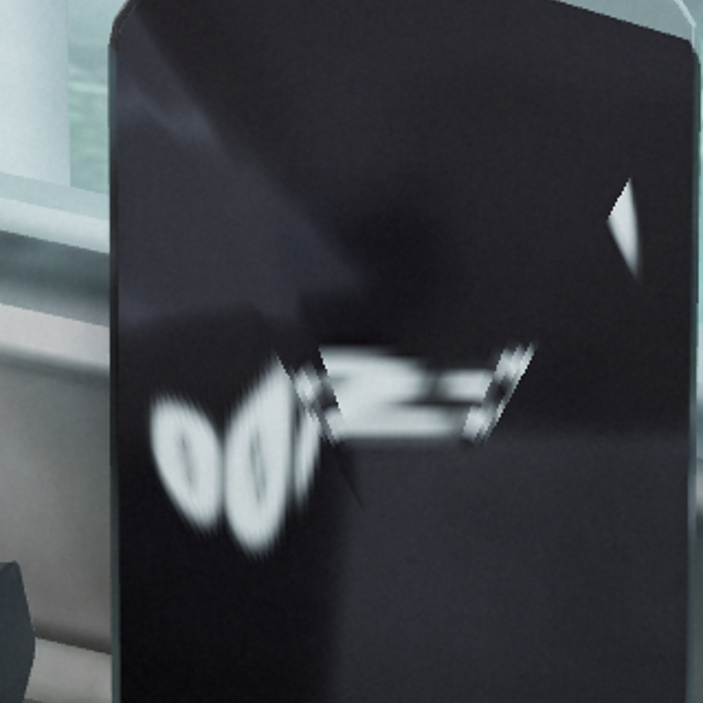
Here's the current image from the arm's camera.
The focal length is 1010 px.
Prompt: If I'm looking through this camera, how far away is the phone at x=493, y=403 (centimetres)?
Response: 12.3cm.

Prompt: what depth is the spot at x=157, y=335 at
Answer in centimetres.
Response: 12.3cm.

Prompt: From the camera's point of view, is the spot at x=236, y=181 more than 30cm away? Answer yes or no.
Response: No.

